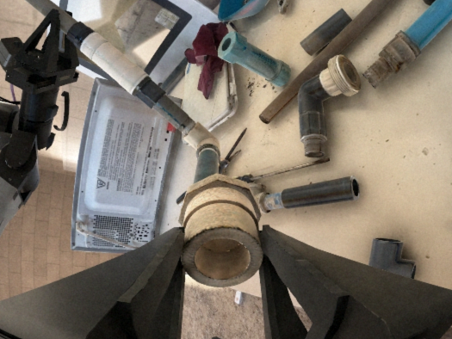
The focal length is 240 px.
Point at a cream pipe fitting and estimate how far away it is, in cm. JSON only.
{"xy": [229, 218], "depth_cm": 8.7}
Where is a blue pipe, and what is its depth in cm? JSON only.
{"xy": [405, 49], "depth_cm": 16.6}
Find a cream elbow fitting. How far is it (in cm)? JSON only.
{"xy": [202, 138], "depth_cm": 27.5}
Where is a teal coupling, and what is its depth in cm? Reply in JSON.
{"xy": [274, 70], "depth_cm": 33.3}
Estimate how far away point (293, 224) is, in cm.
30.9
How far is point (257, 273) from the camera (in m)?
0.347
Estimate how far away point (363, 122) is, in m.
0.239
